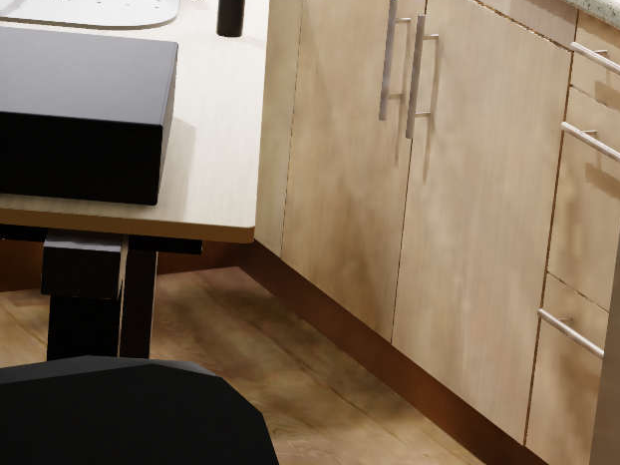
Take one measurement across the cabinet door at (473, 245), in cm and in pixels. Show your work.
True size ≈ 63.6 cm
Edges: (457, 395), (499, 12)
Apparent size = √((499 - 457)² + (395 - 12)²) = 385 px
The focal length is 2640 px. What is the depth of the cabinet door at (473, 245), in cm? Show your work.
Distance from the camera = focal length · true size / apparent size = 2640 · 63.6 / 385 = 436.1 cm
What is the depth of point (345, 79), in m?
4.487
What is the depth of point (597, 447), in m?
3.706
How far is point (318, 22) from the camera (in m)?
4.551
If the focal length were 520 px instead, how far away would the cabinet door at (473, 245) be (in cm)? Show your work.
Distance from the camera = focal length · true size / apparent size = 520 · 63.6 / 385 = 85.9 cm
